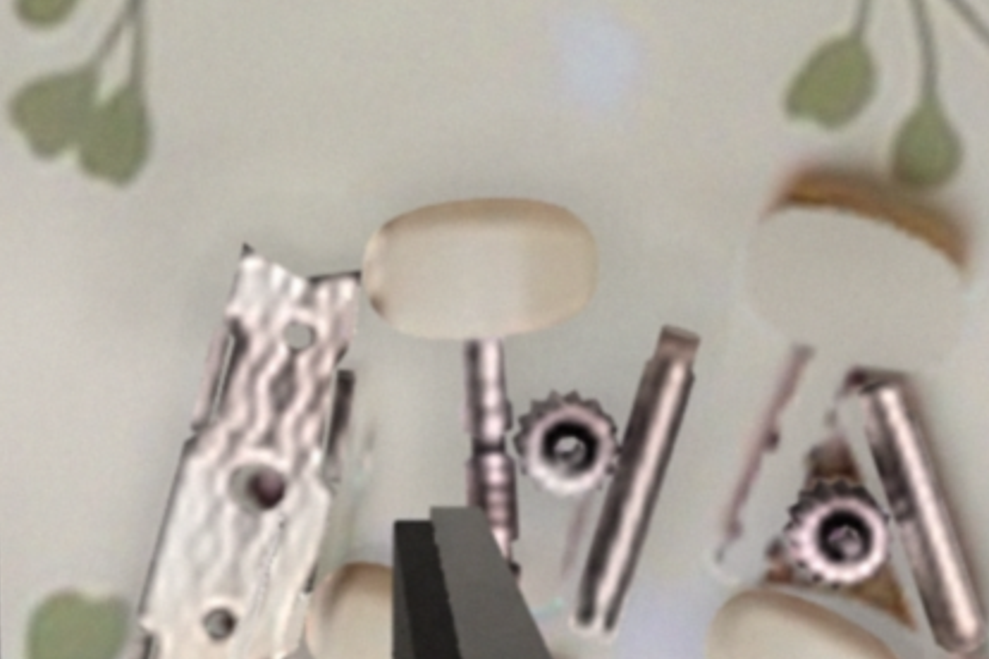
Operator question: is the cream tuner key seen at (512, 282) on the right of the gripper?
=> yep
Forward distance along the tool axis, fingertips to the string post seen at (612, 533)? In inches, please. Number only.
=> 1.7
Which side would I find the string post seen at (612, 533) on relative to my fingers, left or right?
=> right
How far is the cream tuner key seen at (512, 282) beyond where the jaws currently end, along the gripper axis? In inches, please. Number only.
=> 1.6
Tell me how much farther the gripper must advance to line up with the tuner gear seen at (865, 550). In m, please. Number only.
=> 0.044
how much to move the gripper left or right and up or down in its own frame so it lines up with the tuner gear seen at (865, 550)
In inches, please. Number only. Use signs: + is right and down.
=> (2.6, 0.5)
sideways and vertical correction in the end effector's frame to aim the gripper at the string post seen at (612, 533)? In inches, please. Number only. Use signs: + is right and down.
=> (1.6, 0.4)
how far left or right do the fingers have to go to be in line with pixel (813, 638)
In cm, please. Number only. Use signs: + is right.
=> 6.1
